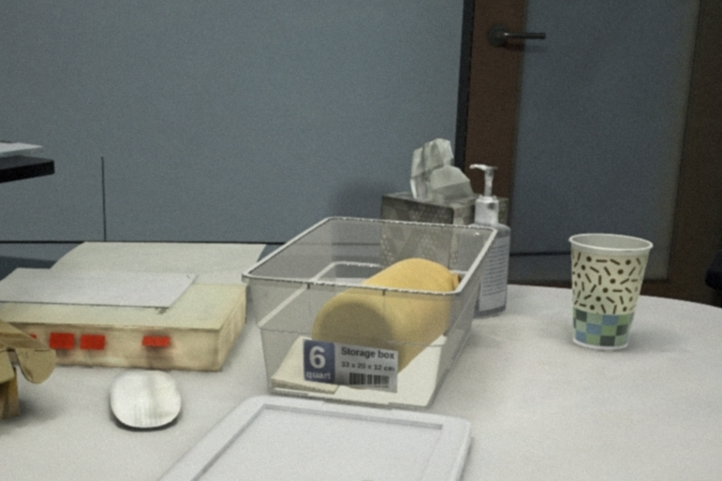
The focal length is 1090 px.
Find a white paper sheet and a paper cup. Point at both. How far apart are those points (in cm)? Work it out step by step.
White paper sheet: pixel (61, 289), depth ≈ 120.1 cm
Paper cup: pixel (617, 268), depth ≈ 114.4 cm
Offset across the image ≈ 59.7 cm
Depth offset = 120.1 − 114.4 = 5.7 cm
Distance = √(offset across the image² + depth offset²) = √(59.7² + 5.7²) = 60.0 cm
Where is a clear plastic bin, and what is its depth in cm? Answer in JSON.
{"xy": [360, 340], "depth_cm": 97.3}
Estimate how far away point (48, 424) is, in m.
0.93
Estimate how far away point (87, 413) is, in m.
0.96
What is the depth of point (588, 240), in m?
1.21
